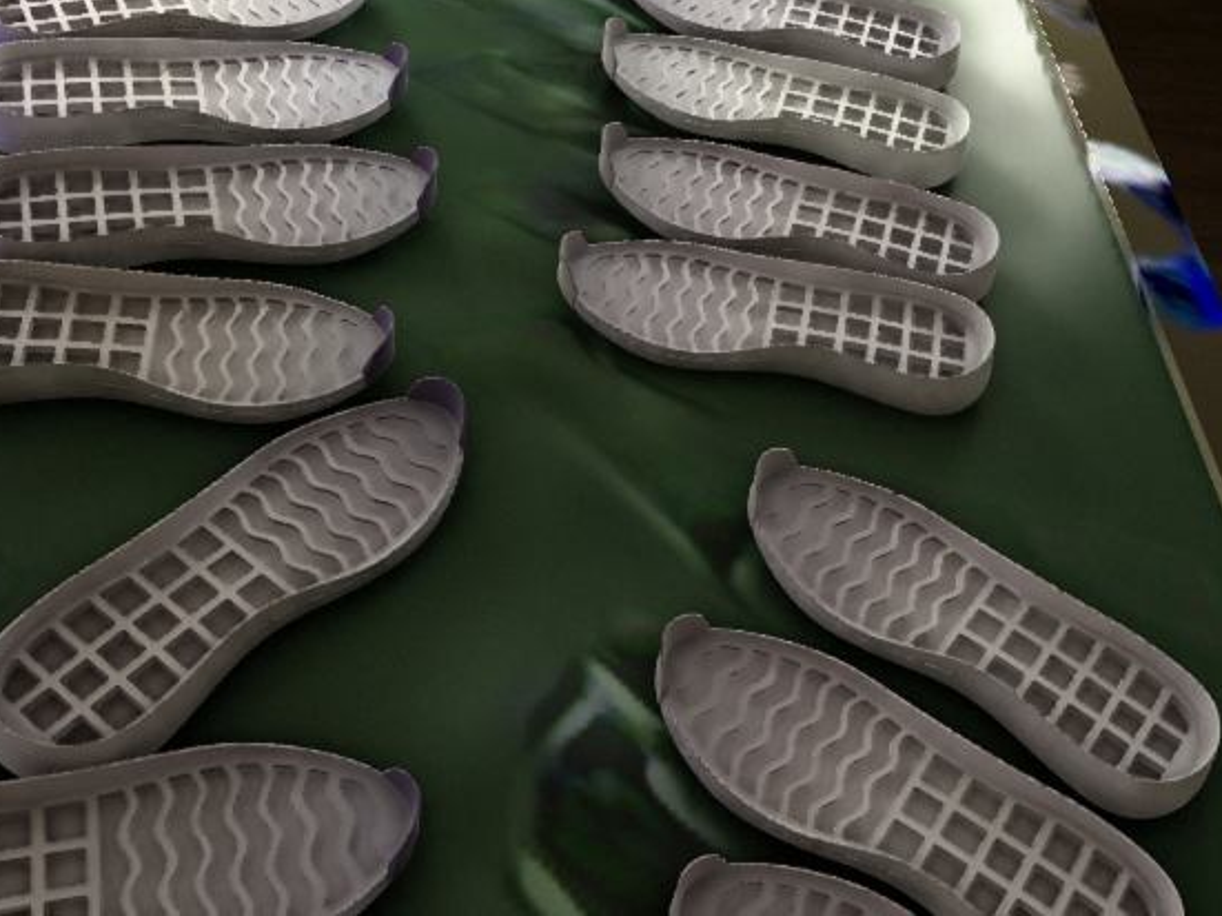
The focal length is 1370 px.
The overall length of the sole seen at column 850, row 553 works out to 0.226 m.
